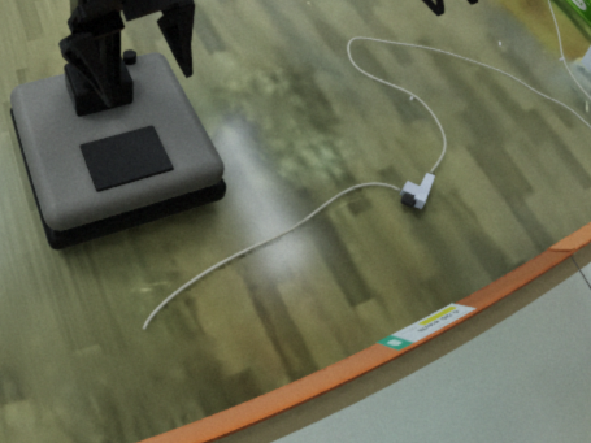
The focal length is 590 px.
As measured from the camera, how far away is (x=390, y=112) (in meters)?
1.959

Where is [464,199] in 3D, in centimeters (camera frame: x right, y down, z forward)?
(53.4, -5.9, 182.5)

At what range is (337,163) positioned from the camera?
1.794 meters

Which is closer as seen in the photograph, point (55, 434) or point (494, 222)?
point (55, 434)

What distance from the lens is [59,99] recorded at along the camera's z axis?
1457 mm

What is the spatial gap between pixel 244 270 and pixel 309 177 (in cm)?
37.3

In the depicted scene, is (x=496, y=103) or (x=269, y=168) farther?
(x=496, y=103)

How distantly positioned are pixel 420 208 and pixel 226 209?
578mm

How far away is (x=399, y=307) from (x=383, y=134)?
0.603 metres

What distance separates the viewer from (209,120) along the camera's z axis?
177.8 centimetres

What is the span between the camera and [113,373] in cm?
131.8

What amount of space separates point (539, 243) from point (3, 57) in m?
1.854

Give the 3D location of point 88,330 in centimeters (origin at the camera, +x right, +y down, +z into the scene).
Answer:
(-48.9, 27.4, 135.6)

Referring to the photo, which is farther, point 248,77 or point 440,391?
point 248,77

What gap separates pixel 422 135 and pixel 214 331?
96.9cm

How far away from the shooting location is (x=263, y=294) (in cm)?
151.5

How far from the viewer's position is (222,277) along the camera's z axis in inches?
59.62

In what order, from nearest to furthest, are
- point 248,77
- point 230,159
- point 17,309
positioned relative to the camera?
point 17,309
point 230,159
point 248,77

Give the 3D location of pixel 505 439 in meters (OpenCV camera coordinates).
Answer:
(0.179, 0.187, 0.460)

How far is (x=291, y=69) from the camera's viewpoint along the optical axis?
197.1 centimetres

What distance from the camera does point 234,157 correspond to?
1.722m

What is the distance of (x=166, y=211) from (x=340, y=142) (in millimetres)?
633

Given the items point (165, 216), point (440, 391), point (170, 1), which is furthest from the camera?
point (165, 216)
